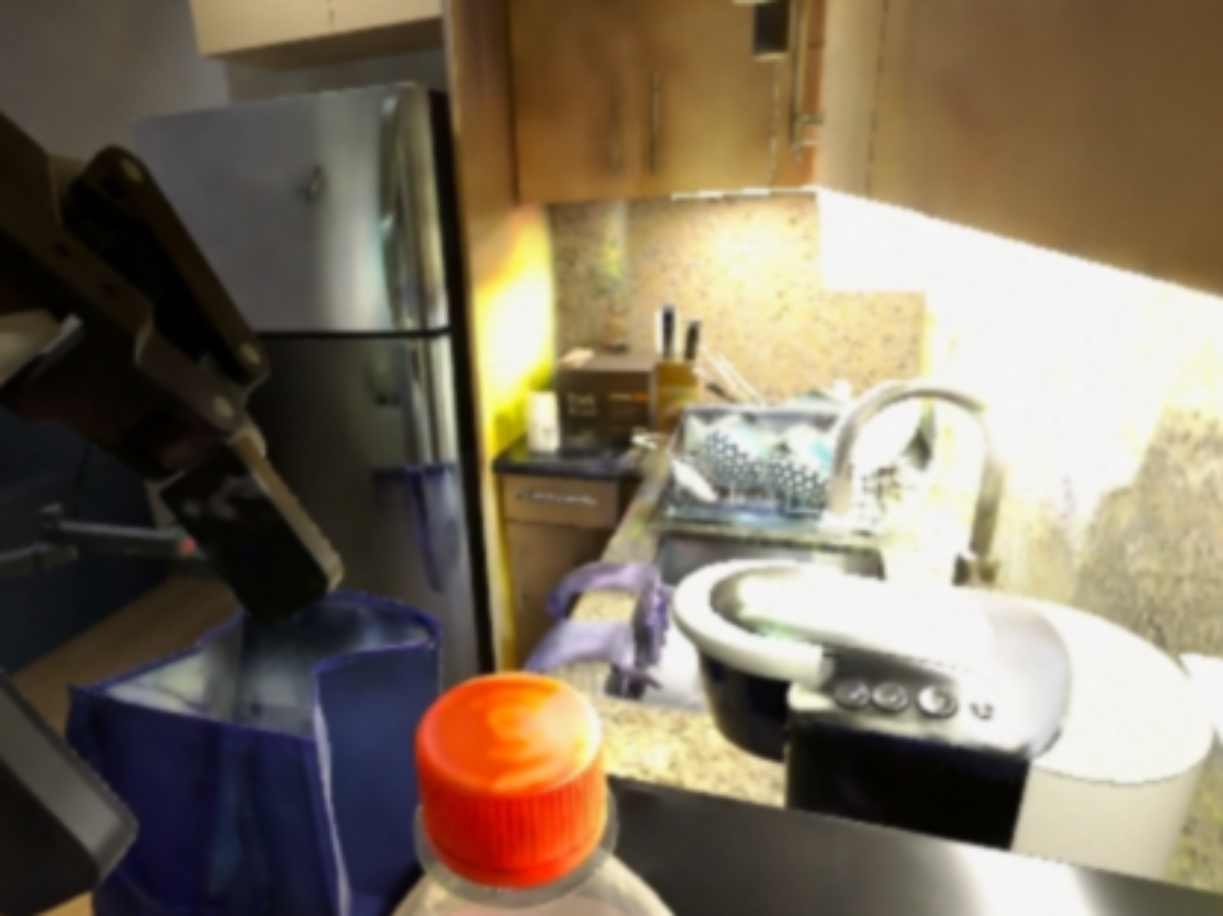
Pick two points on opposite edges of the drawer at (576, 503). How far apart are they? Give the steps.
True size ≈ 28.9 cm
Endpoints: (504, 498), (618, 506)
Size in pixels = √((618 − 504)² + (506 − 498)²) = 114 px
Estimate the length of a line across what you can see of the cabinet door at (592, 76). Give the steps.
True size ≈ 28.8 cm
Endpoints: (513, 76), (636, 76)
Size in pixels = 636 − 513 = 123 px
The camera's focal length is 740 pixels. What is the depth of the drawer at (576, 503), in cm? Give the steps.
Depth = focal length × true size ÷ size in pixels = 740 × 28.9 ÷ 114 = 187.6 cm
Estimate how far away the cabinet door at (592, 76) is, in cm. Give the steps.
Depth = focal length × true size ÷ size in pixels = 740 × 28.8 ÷ 123 = 173.3 cm
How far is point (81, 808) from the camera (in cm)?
8.9
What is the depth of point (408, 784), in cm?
83.0
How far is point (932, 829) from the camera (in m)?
0.432
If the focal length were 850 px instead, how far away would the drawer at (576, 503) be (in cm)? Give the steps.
Depth = focal length × true size ÷ size in pixels = 850 × 28.9 ÷ 114 = 215.5 cm
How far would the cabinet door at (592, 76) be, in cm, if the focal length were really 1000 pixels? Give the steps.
Depth = focal length × true size ÷ size in pixels = 1000 × 28.8 ÷ 123 = 234.1 cm
